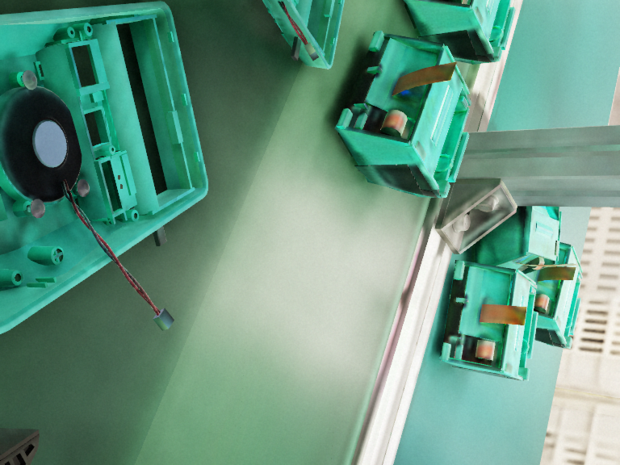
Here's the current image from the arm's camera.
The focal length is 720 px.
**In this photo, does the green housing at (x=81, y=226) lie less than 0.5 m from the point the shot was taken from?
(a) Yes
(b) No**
(a) Yes

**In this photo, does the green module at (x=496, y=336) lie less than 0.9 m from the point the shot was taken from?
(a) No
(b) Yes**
(b) Yes

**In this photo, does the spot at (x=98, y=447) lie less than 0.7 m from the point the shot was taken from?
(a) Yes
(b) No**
(a) Yes

